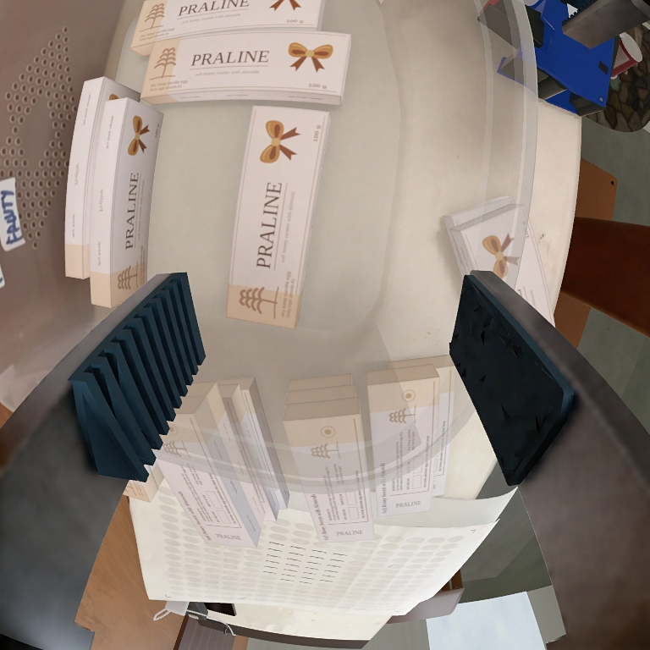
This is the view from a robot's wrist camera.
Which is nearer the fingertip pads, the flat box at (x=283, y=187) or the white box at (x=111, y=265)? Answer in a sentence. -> Between the flat box at (x=283, y=187) and the white box at (x=111, y=265), my fingertips are closest to the flat box.
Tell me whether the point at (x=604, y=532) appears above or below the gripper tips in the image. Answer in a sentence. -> In the image, the point at (x=604, y=532) is below the gripper tips.
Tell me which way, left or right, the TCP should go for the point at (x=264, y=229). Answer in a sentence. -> Relative to the end effector, the point at (x=264, y=229) falls on the left.
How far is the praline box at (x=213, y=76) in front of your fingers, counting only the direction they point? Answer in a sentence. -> Depth-wise, along the approach, the praline box at (x=213, y=76) lies in front of the fingers by 0.166 m.
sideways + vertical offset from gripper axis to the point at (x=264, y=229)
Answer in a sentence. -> To center the point at (x=264, y=229) on the tool axis, the gripper moves 0.042 m to the left and 0.013 m down.
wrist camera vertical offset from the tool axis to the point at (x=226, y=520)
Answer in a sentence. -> In the wrist view, the vertical jog that puts the tool tip in line with the point at (x=226, y=520) is 0.214 m down.
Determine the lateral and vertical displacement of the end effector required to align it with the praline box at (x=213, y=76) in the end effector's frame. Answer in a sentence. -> Aligning the claw with the praline box at (x=213, y=76) in the tool frame takes 0.080 m to the left and 0.100 m up.
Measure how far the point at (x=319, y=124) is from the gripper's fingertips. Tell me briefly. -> Distance from the fingertips to the point at (x=319, y=124): 0.165 m.
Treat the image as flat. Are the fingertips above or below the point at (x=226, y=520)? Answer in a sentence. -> In the image, the fingertips are above the point at (x=226, y=520).
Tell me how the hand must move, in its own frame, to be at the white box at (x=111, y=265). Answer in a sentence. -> In the end effector's own frame, reaching the white box at (x=111, y=265) takes a move of 0.153 m to the left, 0.024 m down and 0.119 m forward.
